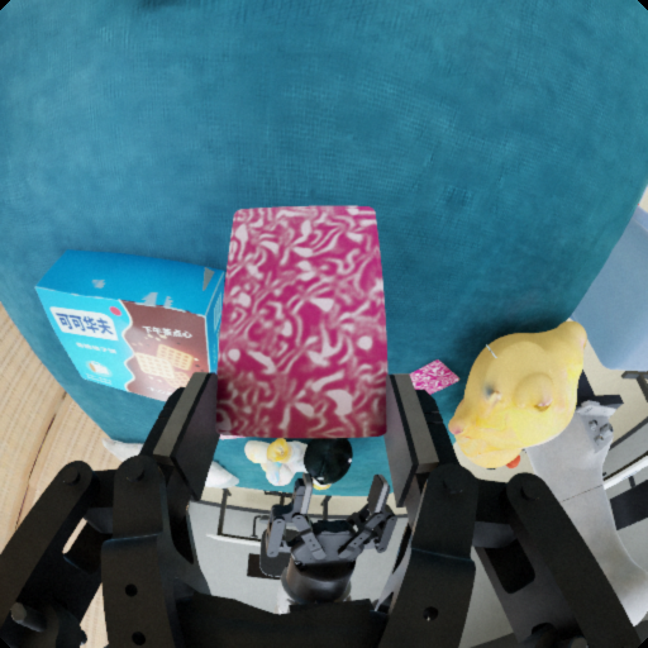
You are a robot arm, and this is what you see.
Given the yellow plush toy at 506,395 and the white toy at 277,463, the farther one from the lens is the white toy.
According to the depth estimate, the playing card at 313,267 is 11.0 centimeters from the camera.
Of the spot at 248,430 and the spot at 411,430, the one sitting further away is the spot at 248,430.
